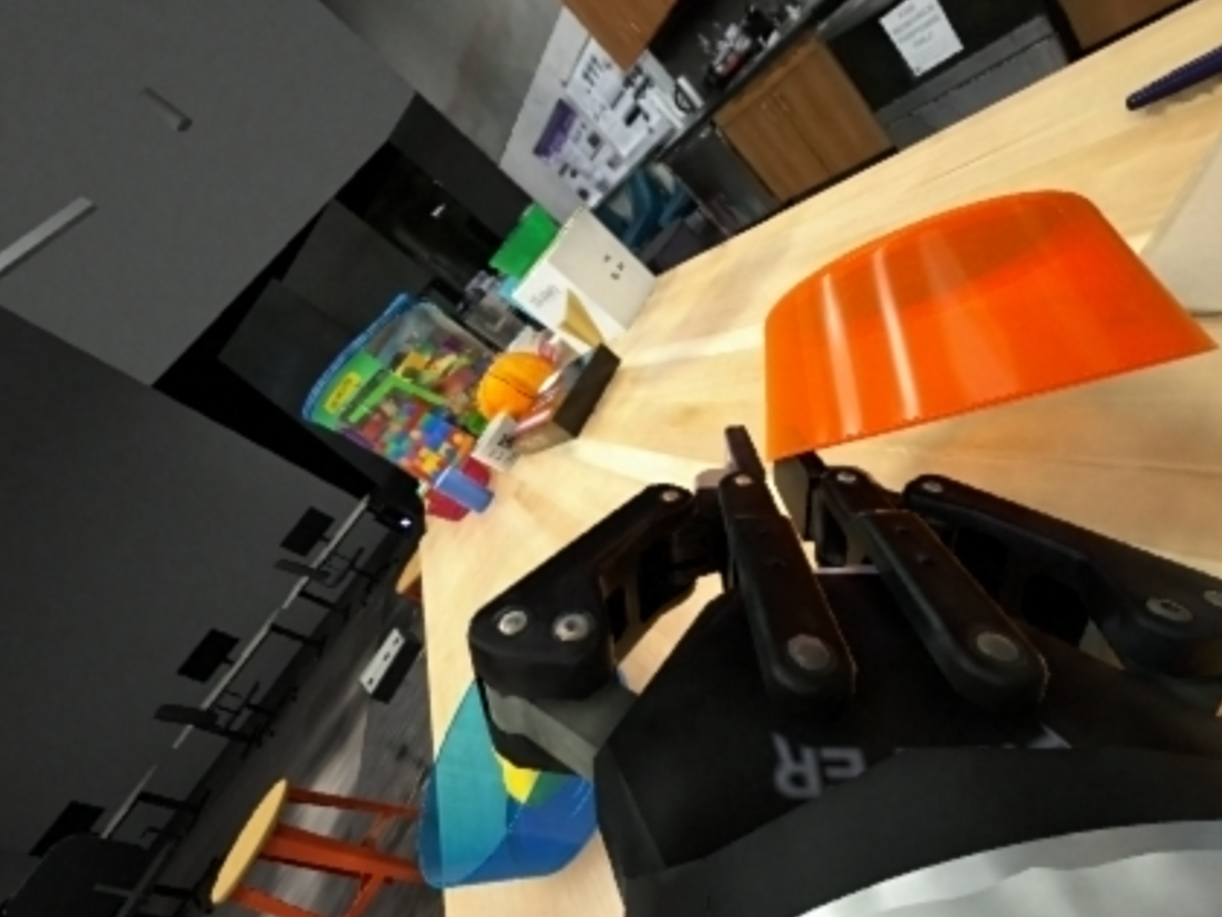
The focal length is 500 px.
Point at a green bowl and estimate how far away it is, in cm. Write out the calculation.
Pixel: (530, 245)
Opposite edges: (503, 273), (549, 215)
Span in the image = √((549 − 503)² + (273 − 215)²) = 74 px
Real span ≈ 10.9 cm
Distance = focal length × real span / span in the image = 500 × 10.9 / 74 = 73.6 cm
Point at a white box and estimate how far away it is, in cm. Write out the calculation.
Pixel: (586, 307)
Opposite edges: (547, 250), (634, 323)
Span in the image = √((634 − 547)² + (323 − 250)²) = 114 px
Real span ≈ 15.7 cm
Distance = focal length × real span / span in the image = 500 × 15.7 / 114 = 68.9 cm
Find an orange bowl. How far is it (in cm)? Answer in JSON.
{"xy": [1022, 280], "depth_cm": 11.1}
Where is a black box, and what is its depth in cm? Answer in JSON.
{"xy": [592, 371], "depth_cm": 63.2}
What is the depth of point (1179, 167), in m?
0.205
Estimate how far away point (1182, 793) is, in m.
0.032
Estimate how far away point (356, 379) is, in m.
0.800
